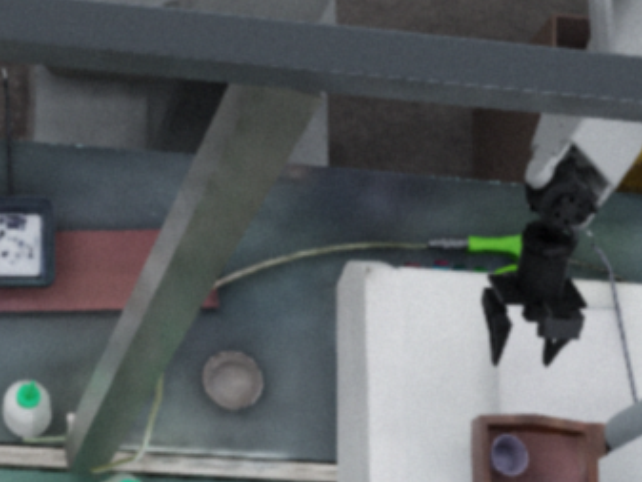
Query: What distance separates the grey metal post near (160, 313) from the camera? Reply in plain English.
Result: Roughly 1.55m.
Query: What's the range from the camera to the point at (454, 21)? Reply in plain English.
Result: The camera is 3.45m from the point at (454, 21).
Query: For the log: distance between the point at (454, 21) and the point at (212, 271)? Reply in plain English.
Result: Around 2.11m, point to point.
Query: Which is at a greater distance from the camera, the white squeeze bottle near (27, 425) or the point at (212, 271)? Reply in plain English.
Result: I think the white squeeze bottle near (27, 425).
Query: Find the depth of the point at (452, 380). Reply in plain English.
Result: About 2.23m from the camera.
Query: Do you think the point at (376, 418) or the point at (216, 208) is closer to the camera? Reply in plain English.
Result: Looks like the point at (216, 208).
